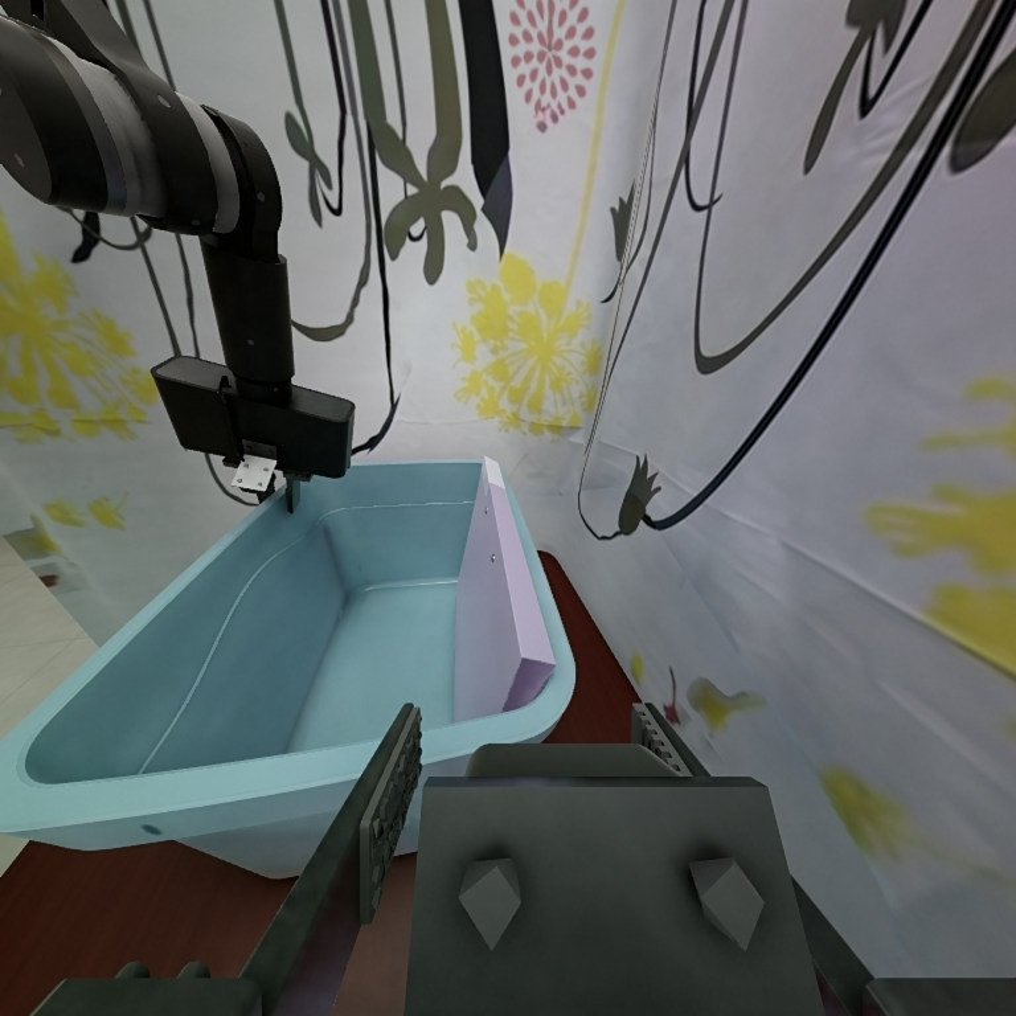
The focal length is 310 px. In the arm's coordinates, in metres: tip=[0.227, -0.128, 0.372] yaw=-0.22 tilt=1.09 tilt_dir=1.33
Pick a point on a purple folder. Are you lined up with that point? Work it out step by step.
Purple folder: pixel (496, 586)
Spot straight below the gripper: (503, 932)
Error right in the picture ≈ -0.014 m
Error up in the picture ≈ 0.135 m
Picture right, in the arm's axes = (cos(yaw), sin(yaw)) = (cos(-0.22), sin(-0.22)) = (0.976, -0.218)
Picture up, in the arm's axes = (-sin(yaw), cos(yaw)) = (0.218, 0.976)
Move = error right × picture right + error up × picture up = -0.014 × (0.976, -0.218) + 0.135 × (0.218, 0.976) = (0.016, 0.135) m
Goal = tip + move = (0.227, -0.128) + (0.016, 0.135) = (0.243, 0.007) m
Length of the move = √(0.016² + 0.135²) = 0.136 m
Lined up (within 0.02 m)? 0.136 ≥ 0.02, so no
